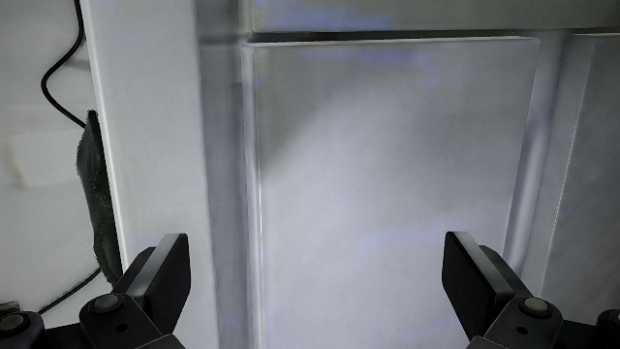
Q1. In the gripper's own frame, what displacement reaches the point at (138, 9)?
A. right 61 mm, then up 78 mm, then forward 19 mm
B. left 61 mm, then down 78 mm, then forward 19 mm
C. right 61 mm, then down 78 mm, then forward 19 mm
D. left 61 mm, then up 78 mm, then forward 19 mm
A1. D

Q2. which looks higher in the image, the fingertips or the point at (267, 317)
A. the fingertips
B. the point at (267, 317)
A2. A

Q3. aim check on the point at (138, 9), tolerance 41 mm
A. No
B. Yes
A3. A

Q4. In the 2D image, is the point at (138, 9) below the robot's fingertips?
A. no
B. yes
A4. A

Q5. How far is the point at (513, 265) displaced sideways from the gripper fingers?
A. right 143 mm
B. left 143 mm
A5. A

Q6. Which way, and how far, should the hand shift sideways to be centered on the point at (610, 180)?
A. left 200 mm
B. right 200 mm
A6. B

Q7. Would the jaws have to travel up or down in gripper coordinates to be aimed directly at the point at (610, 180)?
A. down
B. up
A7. A

